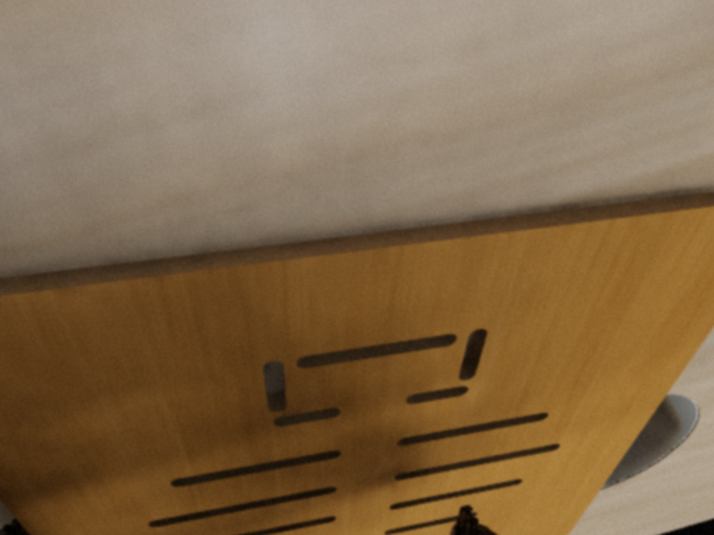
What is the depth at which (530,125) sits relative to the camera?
3.00 inches

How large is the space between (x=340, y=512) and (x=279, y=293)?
0.247 feet

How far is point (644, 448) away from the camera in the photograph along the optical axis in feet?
0.553

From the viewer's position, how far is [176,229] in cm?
7.3

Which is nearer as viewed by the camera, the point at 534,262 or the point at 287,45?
the point at 287,45

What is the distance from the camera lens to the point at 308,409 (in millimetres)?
100

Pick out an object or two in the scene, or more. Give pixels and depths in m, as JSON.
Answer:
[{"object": "wooden slotted board", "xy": [88, 409], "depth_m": 0.086}]

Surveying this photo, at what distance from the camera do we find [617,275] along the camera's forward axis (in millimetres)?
95

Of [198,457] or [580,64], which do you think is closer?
[580,64]

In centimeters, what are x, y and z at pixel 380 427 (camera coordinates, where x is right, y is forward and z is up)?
(0.4, 10.9, -3.2)

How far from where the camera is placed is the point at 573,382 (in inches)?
4.51

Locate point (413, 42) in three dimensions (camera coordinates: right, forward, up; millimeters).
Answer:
(6, 65, 26)

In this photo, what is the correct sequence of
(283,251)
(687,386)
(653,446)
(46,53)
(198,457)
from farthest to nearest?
(653,446)
(687,386)
(198,457)
(283,251)
(46,53)

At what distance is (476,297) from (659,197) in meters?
0.033

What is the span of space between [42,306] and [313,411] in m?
0.049

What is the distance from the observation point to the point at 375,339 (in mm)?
91

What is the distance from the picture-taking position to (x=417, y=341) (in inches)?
3.82

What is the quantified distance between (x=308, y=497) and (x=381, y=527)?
0.030 m
